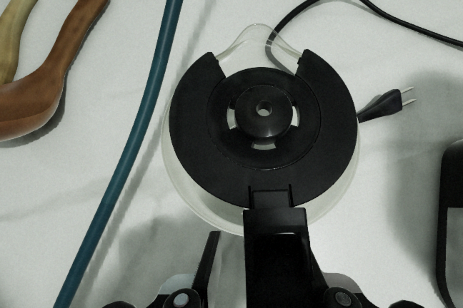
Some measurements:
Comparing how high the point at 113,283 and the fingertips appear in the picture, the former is lower.
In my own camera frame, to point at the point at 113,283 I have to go down.
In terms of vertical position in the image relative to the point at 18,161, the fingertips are further down.
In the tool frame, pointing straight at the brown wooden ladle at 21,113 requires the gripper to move up.
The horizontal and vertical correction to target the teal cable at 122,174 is 8.5 cm left and 3.5 cm up.
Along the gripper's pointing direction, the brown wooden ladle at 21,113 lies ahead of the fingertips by 9.9 cm.
